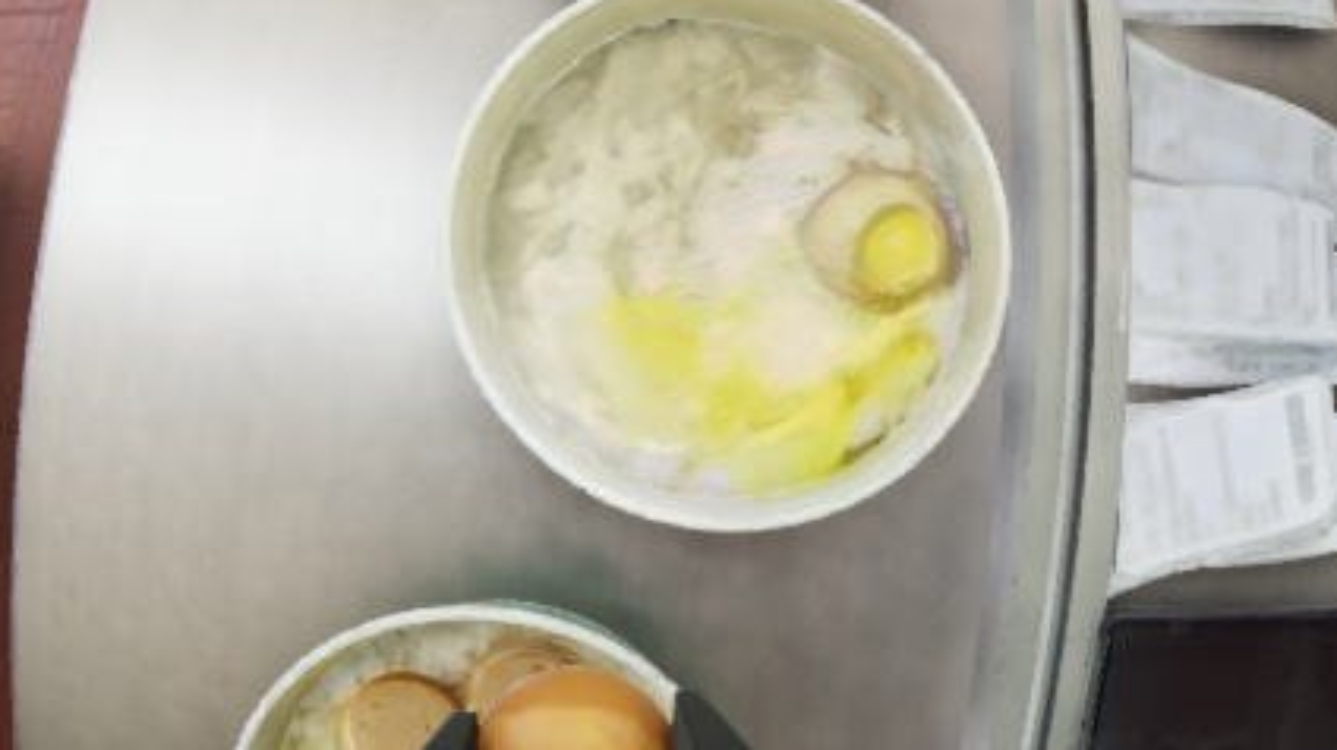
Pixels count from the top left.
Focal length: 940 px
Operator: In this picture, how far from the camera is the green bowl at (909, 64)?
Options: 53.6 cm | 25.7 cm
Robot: 25.7 cm
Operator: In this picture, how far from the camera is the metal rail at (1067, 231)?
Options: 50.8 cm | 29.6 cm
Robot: 29.6 cm
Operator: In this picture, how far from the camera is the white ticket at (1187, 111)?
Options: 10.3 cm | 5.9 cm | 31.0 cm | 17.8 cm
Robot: 31.0 cm
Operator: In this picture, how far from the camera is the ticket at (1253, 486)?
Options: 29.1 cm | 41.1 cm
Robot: 29.1 cm
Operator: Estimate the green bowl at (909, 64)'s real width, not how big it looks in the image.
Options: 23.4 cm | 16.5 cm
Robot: 16.5 cm
